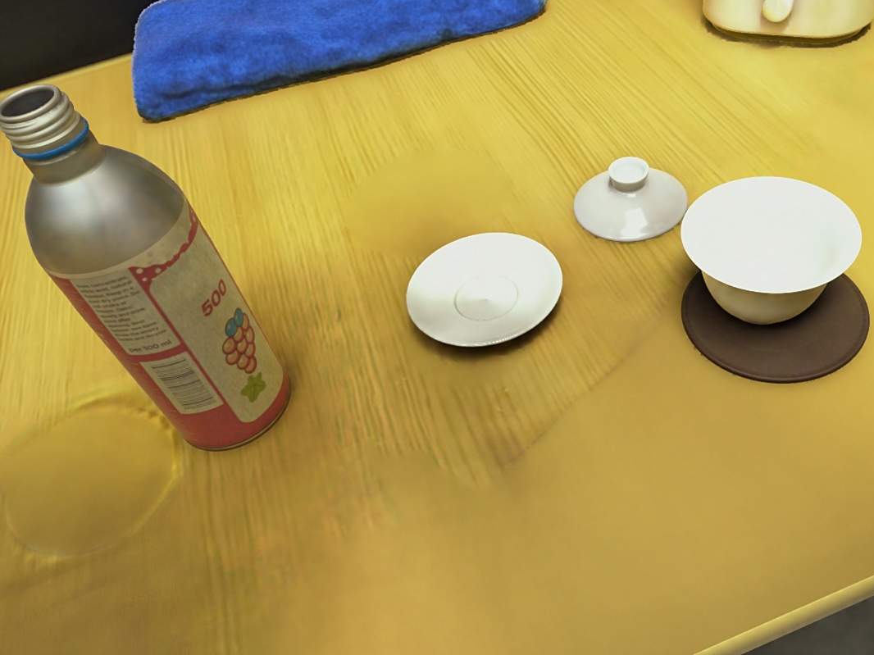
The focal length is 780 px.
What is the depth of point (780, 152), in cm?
52.5
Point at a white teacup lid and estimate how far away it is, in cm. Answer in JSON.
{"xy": [644, 205], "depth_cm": 48.6}
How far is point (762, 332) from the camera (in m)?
0.419
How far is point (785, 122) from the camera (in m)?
0.546
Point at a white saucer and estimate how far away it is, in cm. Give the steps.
Pixel: (516, 293)
Opposite edges: (407, 308), (561, 270)
Apparent size = √((561 - 407)² + (308 - 270)²) = 159 px
True size ≈ 9.1 cm
Distance from the camera = focal length × true size / apparent size = 780 × 9.1 / 159 = 44.6 cm
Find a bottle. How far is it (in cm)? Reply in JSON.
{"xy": [120, 274], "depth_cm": 32.3}
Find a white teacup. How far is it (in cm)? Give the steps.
Pixel: (786, 247)
Opposite edges: (710, 294), (819, 187)
Apparent size = √((819 - 710)² + (294 - 187)²) = 153 px
True size ≈ 8.2 cm
Distance from the camera = focal length × true size / apparent size = 780 × 8.2 / 153 = 41.8 cm
